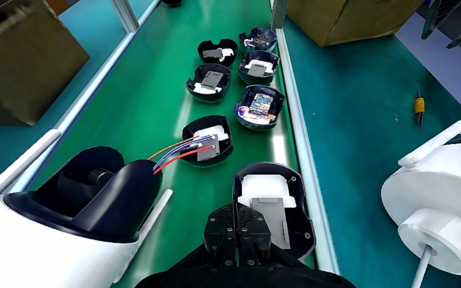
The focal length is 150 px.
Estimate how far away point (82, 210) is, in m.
0.14
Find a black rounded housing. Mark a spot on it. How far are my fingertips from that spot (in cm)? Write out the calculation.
Where the fingertips would meet: at (234, 213), depth ≈ 18.6 cm
Black rounded housing: at (218, 75), depth ≈ 37.9 cm
Forward = object depth − fingertip depth = 37.9 − 18.6 = 19.3 cm
Right of the fingertips ≈ -3.6 cm
Down from the fingertips ≈ -25.5 cm
Straight-line distance = √(forward² + right² + down²) = √(19.3² + (-3.6)² + (-25.5)²) = 32.2 cm
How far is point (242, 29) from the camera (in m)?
0.56
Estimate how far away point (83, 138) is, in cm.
33.2
